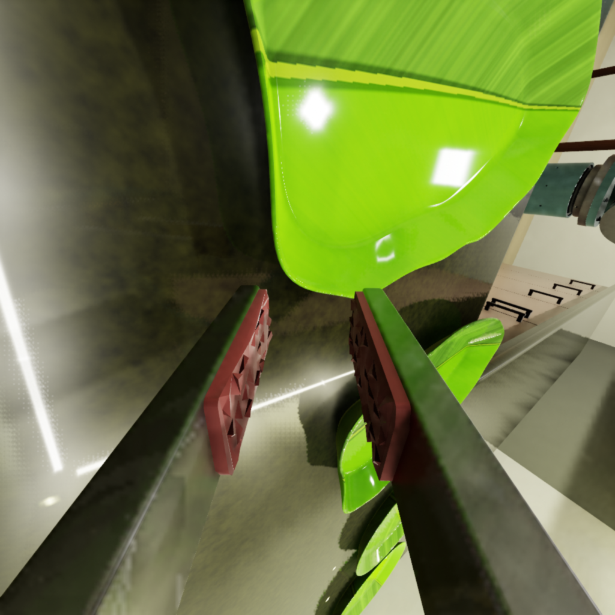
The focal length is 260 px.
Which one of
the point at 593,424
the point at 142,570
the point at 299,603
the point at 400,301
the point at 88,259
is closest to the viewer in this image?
the point at 142,570

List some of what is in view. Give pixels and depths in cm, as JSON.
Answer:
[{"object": "green plate", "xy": [377, 544], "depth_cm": 41.6}]

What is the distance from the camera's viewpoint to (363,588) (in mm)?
498

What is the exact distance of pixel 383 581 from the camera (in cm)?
53.2

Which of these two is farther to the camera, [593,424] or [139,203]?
[593,424]

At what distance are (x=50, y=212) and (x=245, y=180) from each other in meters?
0.06

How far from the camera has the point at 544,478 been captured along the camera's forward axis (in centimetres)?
94.4

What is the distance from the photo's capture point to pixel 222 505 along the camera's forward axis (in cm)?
15.4

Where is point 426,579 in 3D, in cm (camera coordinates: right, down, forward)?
(1.3, 3.0, 2.9)

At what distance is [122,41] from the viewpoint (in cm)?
6.3

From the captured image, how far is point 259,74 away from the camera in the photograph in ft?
0.20

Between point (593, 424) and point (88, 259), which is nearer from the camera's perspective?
point (88, 259)

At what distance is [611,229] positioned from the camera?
0.46m

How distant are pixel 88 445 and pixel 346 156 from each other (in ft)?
0.48

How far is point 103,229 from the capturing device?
7.4 centimetres

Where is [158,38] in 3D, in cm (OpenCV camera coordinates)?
(-3.8, -6.9, 6.6)

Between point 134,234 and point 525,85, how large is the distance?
23.5 centimetres

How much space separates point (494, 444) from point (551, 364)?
1.362 feet
